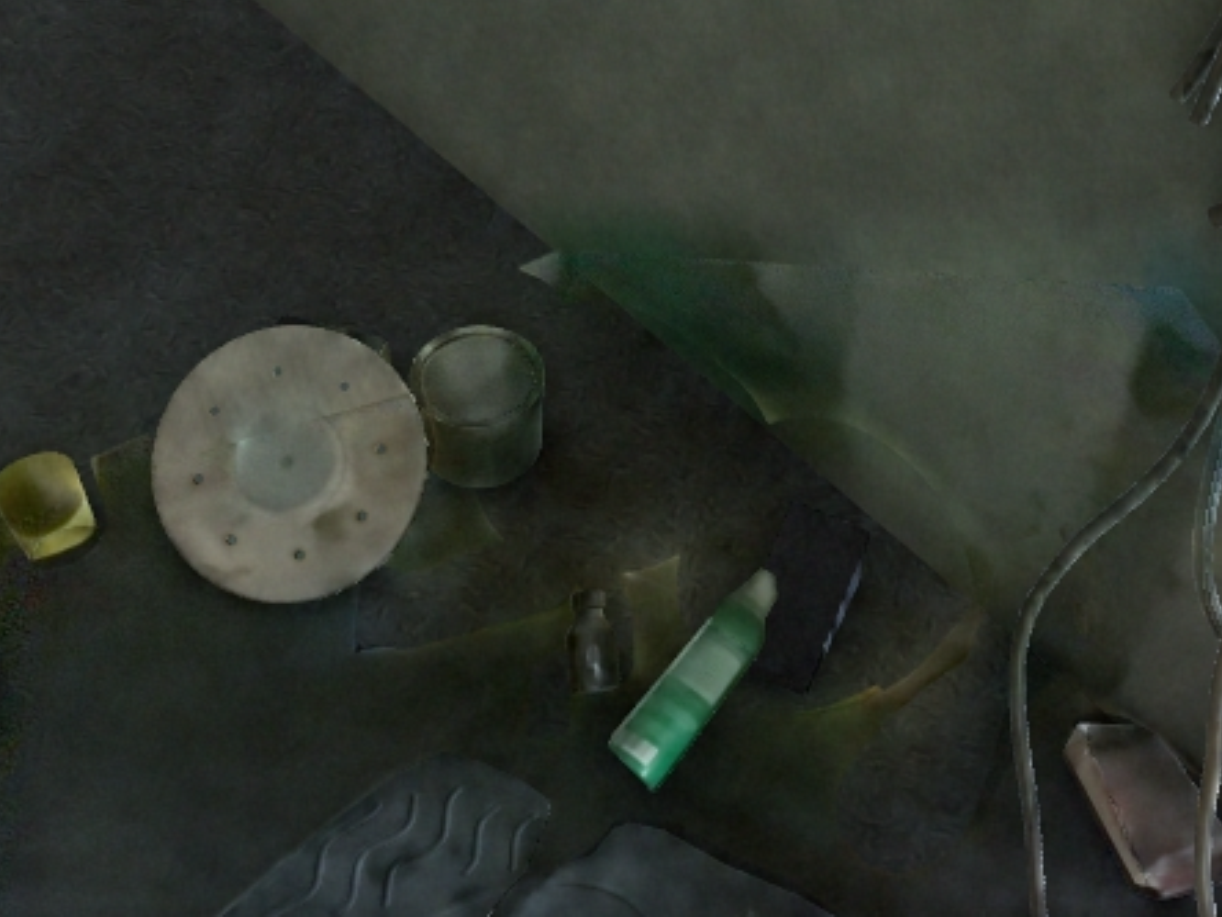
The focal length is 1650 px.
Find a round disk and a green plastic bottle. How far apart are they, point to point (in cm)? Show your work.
Round disk: pixel (304, 436), depth ≈ 83.5 cm
Green plastic bottle: pixel (708, 654), depth ≈ 77.5 cm
Difference across the image ≈ 23.1 cm
Depth difference = 83.5 - 77.5 = 6.0 cm
Total distance = sqrt(difference across the image^2 + depth difference^2) = sqrt(23.1^2 + 6.0^2) = 23.9 cm
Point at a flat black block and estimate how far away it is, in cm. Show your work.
Position in the image: (816, 587)
Edges: (769, 680), (834, 517)
Span in the image = sqrt((834 - 769)^2 + (680 - 517)^2) = 175 px
Actual span ≈ 8.7 cm
Distance = focal length * actual span / span in the image = 1650 * 8.7 / 175 = 82.0 cm
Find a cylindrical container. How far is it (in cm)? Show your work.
Position in the image: (469, 417)
Edges: (477, 325), (477, 486)
Span in the image = 486 - 325 = 161 px
Actual span ≈ 8.6 cm
Distance = focal length * actual span / span in the image = 1650 * 8.6 / 161 = 88.1 cm
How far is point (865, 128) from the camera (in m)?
0.744
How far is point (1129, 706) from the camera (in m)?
0.827
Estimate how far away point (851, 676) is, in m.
0.842
